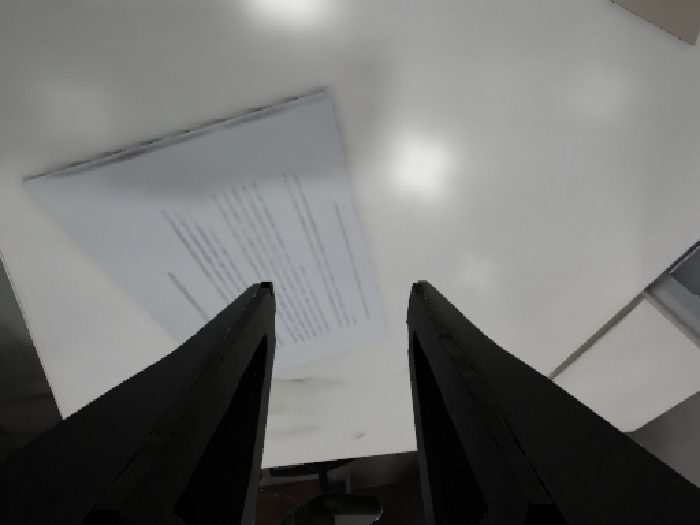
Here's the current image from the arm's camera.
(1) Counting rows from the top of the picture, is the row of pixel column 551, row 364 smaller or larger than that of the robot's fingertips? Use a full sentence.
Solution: The row number is larger for pixel column 551, row 364.
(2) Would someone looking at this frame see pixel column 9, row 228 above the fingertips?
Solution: Yes.
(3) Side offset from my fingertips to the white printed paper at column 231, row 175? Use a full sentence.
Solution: The left/right gap between the gripper fingers and the white printed paper at column 231, row 175 measures 0.058 m left.
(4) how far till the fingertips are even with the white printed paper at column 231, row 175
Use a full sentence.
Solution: In the gripper's forward direction, the gap from the tips to the white printed paper at column 231, row 175 measures 0.100 m.
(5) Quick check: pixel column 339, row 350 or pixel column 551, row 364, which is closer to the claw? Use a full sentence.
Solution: Of pixel column 551, row 364 and pixel column 339, row 350, the fingertips are closer to pixel column 339, row 350.
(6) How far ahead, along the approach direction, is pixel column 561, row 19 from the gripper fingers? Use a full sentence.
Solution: The forward offset of pixel column 561, row 19 from the gripper's fingertips along the approach axis is 0.133 m.
